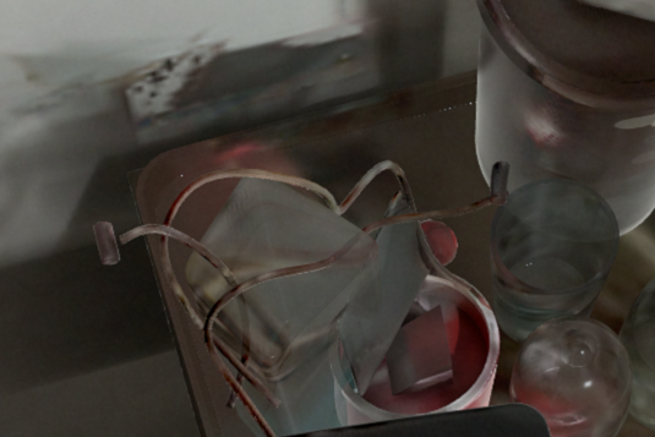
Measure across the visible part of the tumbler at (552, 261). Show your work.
True size ≈ 7.1 cm
Opposite edges: (490, 261), (614, 261)
Apparent size = 614 - 490 = 124 px
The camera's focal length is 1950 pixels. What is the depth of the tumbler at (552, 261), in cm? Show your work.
Distance = focal length × true size / apparent size = 1950 × 7.1 / 124 = 111.7 cm
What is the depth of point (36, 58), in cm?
116.1
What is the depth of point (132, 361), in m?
1.612
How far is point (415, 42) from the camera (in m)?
1.280
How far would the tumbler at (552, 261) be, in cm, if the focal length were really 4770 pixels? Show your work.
Distance = focal length × true size / apparent size = 4770 × 7.1 / 124 = 273.1 cm
